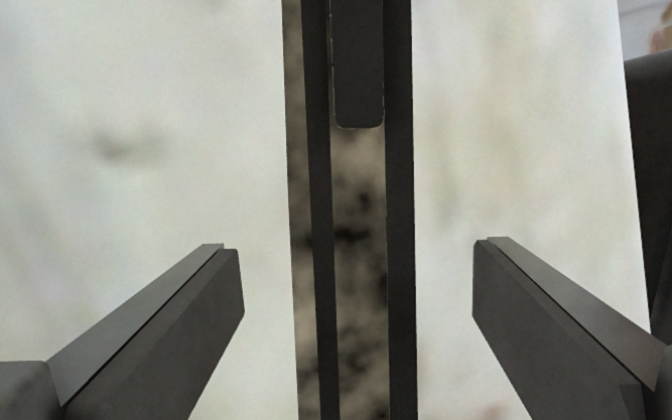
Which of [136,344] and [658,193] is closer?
[136,344]

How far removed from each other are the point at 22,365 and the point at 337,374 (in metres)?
0.06

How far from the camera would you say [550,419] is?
43mm

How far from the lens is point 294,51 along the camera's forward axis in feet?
0.22

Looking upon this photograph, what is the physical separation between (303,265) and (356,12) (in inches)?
1.72

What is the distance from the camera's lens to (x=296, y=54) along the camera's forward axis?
0.07 metres

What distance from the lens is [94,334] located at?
0.149 ft

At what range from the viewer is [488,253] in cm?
6.4

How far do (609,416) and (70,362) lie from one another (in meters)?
0.05

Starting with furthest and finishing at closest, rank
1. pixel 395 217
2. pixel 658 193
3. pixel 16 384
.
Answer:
pixel 658 193
pixel 395 217
pixel 16 384

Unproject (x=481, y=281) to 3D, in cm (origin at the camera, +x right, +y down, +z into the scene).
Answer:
(2.7, 1.3, 6.8)

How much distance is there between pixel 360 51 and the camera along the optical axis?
6.2cm

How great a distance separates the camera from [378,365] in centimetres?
7.7

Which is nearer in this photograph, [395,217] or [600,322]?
[600,322]

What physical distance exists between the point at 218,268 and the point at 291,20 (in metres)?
0.04

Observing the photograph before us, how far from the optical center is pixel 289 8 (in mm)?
65

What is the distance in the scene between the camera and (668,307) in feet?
0.52

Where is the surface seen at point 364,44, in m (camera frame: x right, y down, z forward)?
(0.005, -0.026, 0.062)

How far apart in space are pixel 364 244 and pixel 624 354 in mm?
44

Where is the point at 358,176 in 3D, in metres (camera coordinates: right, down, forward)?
(0.004, -0.006, 0.070)

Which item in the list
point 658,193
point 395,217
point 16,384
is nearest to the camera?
point 16,384
